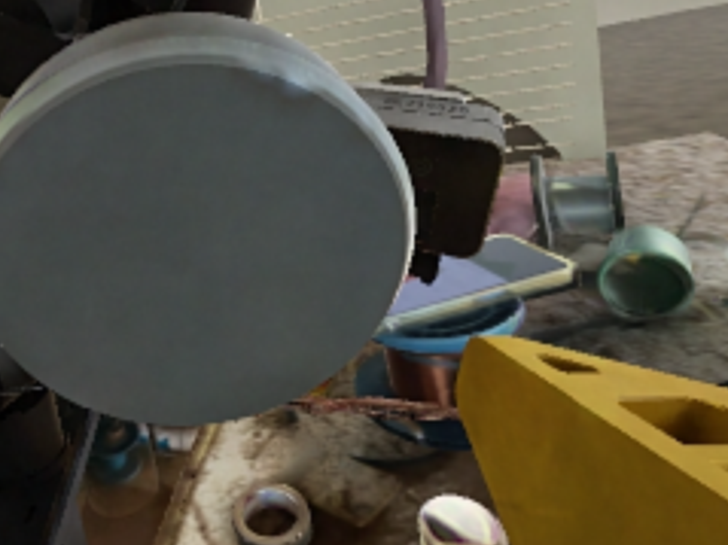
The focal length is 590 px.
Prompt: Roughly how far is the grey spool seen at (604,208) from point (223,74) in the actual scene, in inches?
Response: 26.6 inches

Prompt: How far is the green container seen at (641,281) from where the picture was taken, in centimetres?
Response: 62.5 centimetres

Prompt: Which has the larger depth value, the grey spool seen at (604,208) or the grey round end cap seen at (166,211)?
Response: the grey spool

